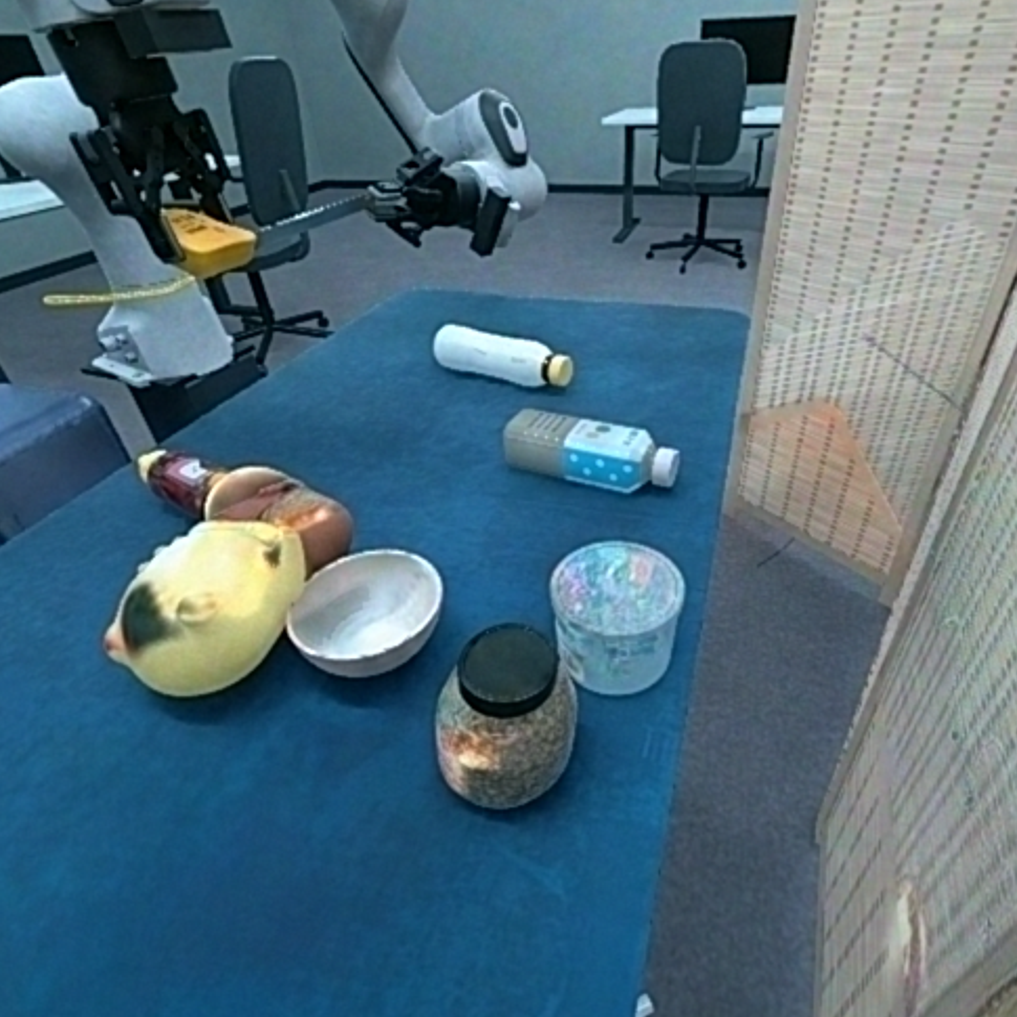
<question>Distance of the plush toy at (231, 617) relative to the white bowl at (372, 625) (centimeters)? Just the number.</question>
<answer>12.8</answer>
<question>At what distance from the camera does the square bottle at (623, 451) appear (centimeters)? Just the number.</question>
<answer>65.8</answer>
<question>Determine whether the white bowl at (372, 625) is narrower than 20 cm. Answer yes or no.</question>
<answer>yes</answer>
<question>Exceeds 10 cm in width: the square bottle at (623, 451)? Answer yes or no.</question>
<answer>no</answer>
<question>I'm curious how wide the plush toy at (231, 617) is. (Unit: centimeters) Just the number.</question>
<answer>11.0</answer>
<question>Can you estimate how long the square bottle at (623, 451) is (centimeters)? Just the number.</question>
<answer>17.5</answer>
<question>Longest side of the plush toy at (231, 617) — how long (centimeters)? Just the number.</question>
<answer>18.8</answer>
